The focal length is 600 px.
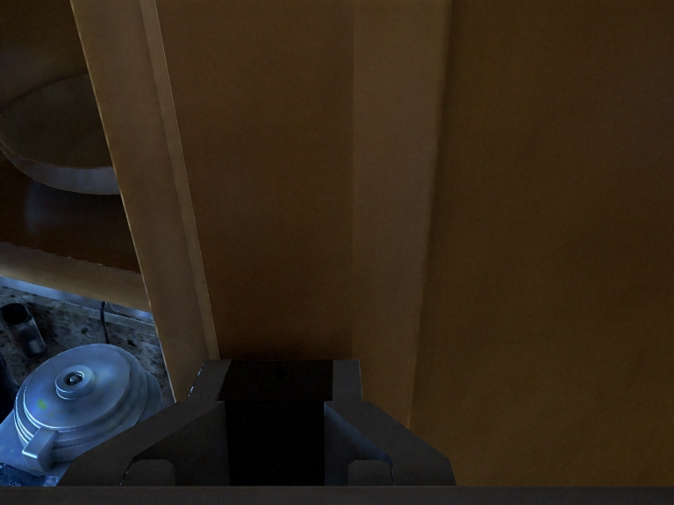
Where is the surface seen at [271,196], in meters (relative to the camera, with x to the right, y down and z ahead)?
(-0.011, -0.009, 0.098)

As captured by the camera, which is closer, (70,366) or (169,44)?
(169,44)

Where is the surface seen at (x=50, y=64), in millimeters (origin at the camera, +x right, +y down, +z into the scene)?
(-303, -199, 637)

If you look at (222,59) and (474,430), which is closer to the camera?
(222,59)

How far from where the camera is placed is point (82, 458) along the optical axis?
0.081 m

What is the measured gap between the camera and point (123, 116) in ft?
0.286

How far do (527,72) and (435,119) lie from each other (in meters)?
0.020

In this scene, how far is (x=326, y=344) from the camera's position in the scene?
12.2 centimetres

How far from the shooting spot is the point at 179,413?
0.093 metres

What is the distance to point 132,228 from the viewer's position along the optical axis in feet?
0.326

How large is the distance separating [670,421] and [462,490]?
0.608ft

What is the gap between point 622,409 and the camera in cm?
19.8

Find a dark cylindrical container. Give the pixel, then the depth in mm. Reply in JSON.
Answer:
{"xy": [25, 337], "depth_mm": 1045}

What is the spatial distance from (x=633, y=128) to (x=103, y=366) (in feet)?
2.738

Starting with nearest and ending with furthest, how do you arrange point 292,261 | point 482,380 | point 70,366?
point 292,261, point 482,380, point 70,366

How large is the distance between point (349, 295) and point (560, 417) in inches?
4.28

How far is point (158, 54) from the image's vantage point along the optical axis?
0.268 ft

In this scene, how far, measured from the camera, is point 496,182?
0.413 feet
